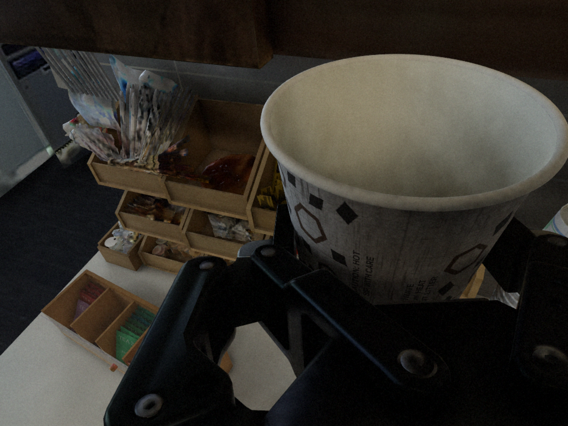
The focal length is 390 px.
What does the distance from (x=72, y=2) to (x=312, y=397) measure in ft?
0.996

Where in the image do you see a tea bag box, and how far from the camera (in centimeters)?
[112, 325], 70.5 centimeters

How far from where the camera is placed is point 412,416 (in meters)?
0.070

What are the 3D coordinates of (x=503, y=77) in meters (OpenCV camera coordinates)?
(0.074, -0.046, 0.130)

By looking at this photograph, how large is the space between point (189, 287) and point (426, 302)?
2.49 inches

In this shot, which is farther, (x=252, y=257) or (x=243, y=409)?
(x=252, y=257)

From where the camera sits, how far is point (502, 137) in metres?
0.135

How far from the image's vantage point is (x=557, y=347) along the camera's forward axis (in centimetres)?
7.4

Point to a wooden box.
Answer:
(124, 258)

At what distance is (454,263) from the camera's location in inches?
4.38

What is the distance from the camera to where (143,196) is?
0.837 metres

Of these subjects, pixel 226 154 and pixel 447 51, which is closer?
pixel 447 51

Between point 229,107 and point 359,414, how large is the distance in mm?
665

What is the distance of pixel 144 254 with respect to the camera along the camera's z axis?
895 mm

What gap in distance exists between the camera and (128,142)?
678 mm

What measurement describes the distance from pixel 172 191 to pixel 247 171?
0.134 metres

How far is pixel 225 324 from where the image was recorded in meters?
0.119

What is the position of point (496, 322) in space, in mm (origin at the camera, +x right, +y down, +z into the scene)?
(50, 26, 91)

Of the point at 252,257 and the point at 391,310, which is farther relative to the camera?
the point at 252,257
